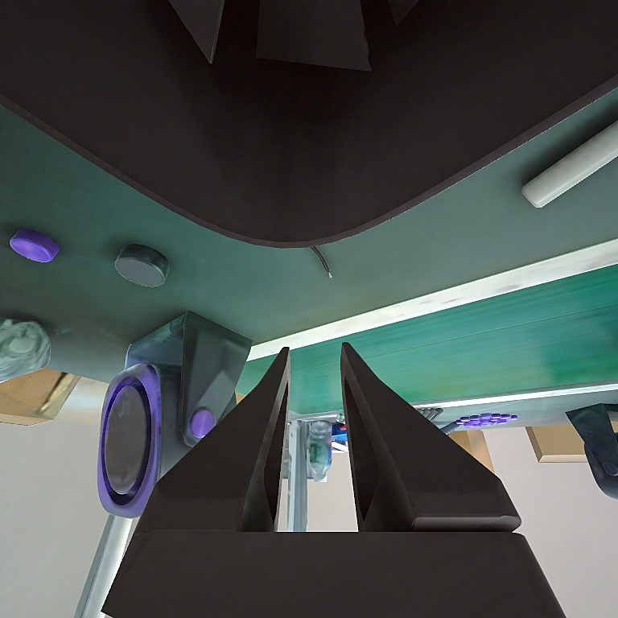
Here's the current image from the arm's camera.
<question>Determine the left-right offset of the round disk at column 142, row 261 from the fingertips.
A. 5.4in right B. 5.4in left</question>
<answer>B.</answer>
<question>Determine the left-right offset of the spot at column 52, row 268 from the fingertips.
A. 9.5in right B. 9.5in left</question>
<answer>B.</answer>
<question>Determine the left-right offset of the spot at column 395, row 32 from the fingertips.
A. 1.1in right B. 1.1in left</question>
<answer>A.</answer>
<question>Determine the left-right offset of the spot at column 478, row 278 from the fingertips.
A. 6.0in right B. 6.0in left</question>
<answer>A.</answer>
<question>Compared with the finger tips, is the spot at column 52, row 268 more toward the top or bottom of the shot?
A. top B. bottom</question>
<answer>A.</answer>
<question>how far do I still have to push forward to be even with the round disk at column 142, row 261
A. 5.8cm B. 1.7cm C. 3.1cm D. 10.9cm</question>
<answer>D.</answer>
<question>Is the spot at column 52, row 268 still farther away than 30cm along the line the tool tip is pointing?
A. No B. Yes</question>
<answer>A.</answer>
